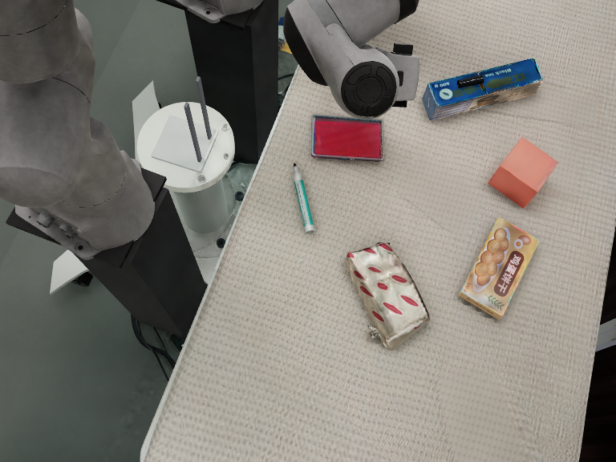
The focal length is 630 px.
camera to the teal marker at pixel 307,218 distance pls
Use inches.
41.0 in.
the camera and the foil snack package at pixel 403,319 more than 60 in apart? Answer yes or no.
No.
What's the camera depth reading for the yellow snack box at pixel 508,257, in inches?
40.4 in.
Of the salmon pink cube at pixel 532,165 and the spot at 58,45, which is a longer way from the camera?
The salmon pink cube at pixel 532,165.
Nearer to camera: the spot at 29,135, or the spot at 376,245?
The spot at 29,135.
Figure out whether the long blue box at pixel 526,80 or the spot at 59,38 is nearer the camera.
The spot at 59,38.
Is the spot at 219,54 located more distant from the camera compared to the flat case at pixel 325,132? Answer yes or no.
Yes.
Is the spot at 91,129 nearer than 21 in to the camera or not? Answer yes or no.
No.
